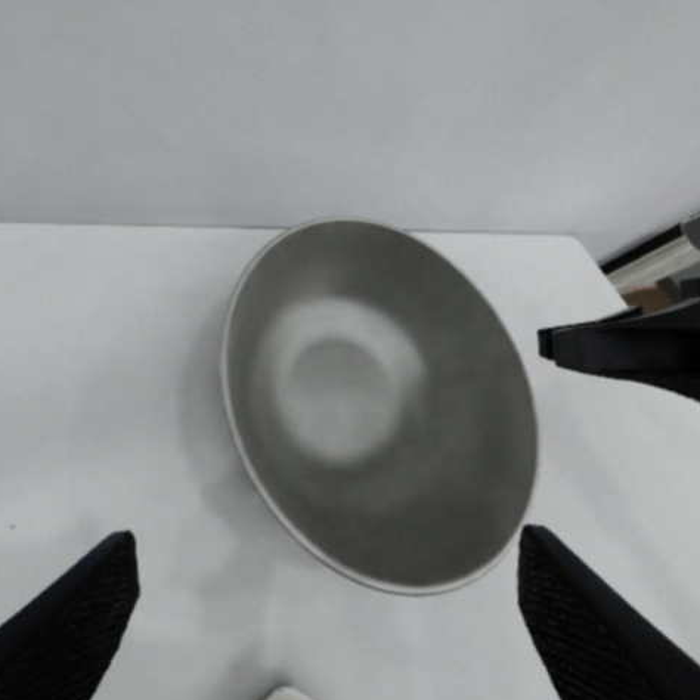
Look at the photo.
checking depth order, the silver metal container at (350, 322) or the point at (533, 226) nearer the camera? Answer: silver metal container at (350, 322)
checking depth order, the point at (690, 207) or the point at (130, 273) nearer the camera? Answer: point at (130, 273)
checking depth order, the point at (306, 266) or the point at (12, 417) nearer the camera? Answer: point at (12, 417)
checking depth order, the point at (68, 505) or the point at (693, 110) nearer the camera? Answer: point at (68, 505)
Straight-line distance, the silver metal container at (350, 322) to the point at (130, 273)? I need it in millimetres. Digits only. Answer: 180
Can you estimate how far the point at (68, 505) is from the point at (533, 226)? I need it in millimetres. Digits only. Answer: 669
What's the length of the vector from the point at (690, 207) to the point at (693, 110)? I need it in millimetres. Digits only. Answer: 605
